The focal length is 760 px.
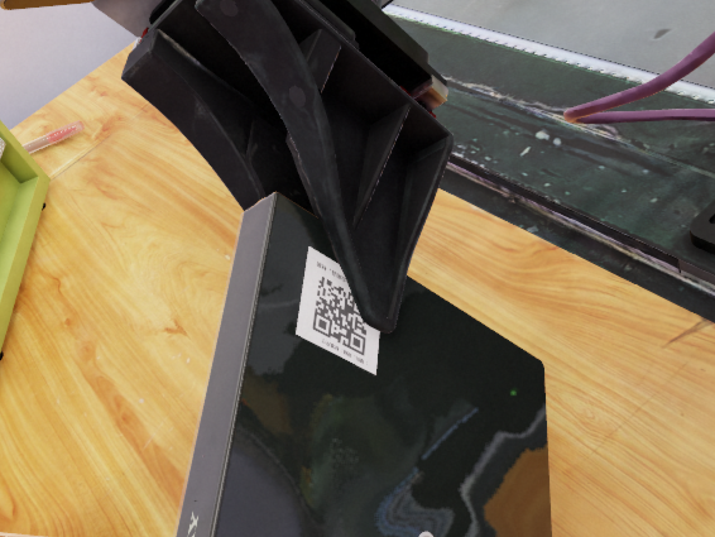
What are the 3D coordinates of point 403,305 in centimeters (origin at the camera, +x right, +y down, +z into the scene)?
(1.6, 1.3, 26.6)

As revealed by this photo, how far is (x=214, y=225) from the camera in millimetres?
616

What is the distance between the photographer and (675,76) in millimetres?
343

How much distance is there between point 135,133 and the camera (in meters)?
0.780

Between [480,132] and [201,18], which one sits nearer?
[201,18]

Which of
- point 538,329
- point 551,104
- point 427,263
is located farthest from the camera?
point 551,104

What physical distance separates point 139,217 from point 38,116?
0.333 metres

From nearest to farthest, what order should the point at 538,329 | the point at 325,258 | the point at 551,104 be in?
the point at 325,258 → the point at 538,329 → the point at 551,104

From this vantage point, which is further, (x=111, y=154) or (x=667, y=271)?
(x=111, y=154)

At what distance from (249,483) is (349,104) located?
139 mm

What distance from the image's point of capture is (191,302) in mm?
559

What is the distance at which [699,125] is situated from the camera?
48.4 centimetres

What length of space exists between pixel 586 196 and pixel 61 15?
76.5cm

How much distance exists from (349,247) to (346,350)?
3.4 centimetres

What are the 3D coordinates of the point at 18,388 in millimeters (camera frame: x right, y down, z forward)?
(-255, 90, 565)

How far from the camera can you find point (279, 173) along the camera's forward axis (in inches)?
10.71

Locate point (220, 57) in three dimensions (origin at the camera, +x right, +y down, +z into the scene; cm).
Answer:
(-4.8, -7.3, 26.4)

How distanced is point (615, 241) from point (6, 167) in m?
0.575

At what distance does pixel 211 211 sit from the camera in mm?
631

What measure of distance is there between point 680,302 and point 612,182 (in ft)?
0.317

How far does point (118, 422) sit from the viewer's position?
50.1cm

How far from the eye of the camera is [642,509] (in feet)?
1.117

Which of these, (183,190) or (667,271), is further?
(183,190)
